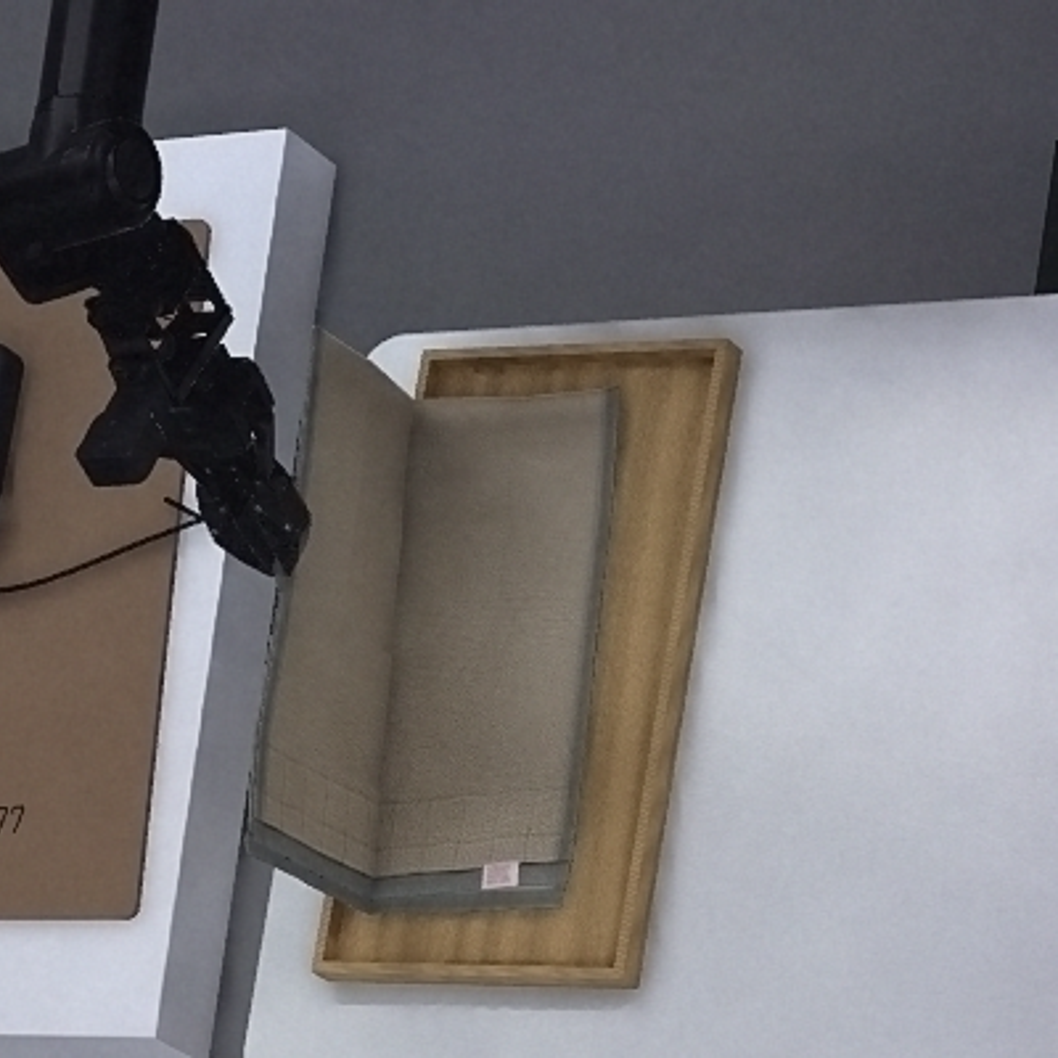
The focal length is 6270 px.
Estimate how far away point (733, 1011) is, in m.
4.409
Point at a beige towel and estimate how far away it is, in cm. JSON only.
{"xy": [488, 644], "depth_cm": 461.4}
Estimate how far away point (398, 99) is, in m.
5.853
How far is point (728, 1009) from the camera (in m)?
4.412
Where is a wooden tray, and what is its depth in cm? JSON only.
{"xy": [683, 630], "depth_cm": 452.2}
